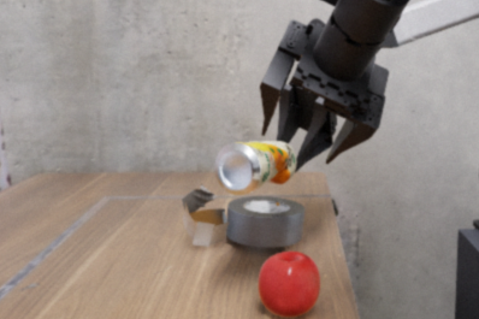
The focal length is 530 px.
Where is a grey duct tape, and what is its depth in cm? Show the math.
Location: (276, 220)
Endpoints: (184, 213), (303, 223)
Apparent size = √((303 − 184)² + (223 − 213)²) = 119 px
Real size ≈ 19.5 cm
Distance from the camera = focal length × real size / apparent size = 530 × 19.5 / 119 = 86.8 cm
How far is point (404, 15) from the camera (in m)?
0.845
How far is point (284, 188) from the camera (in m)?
1.234
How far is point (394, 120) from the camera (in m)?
1.393
